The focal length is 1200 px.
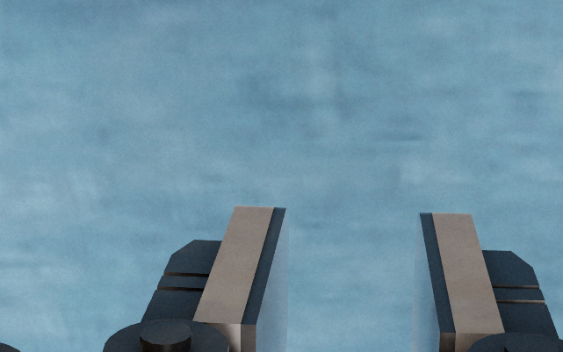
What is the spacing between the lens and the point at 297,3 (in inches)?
8.90

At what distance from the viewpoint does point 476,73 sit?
23.2 centimetres

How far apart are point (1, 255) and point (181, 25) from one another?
0.246 feet

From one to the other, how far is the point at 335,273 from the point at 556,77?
0.221ft

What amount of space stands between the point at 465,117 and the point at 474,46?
0.054 ft

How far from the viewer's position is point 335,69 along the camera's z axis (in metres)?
0.234

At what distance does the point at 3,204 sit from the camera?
0.857 feet

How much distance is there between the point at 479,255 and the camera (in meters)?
0.141

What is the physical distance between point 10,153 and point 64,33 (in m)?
0.033

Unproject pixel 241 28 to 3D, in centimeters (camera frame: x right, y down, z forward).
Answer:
(-0.8, -2.8, 23.0)

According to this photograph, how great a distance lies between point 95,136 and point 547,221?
9.6 centimetres

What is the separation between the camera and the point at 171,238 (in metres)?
0.263

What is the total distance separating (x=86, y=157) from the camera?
25.2 centimetres

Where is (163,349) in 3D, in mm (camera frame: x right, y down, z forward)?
(-11, 16, 114)

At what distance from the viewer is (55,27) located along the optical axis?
234 mm

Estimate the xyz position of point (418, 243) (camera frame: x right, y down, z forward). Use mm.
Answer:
(18, 9, 154)

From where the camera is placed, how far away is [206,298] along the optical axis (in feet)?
0.424

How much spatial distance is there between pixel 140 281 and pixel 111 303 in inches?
0.40
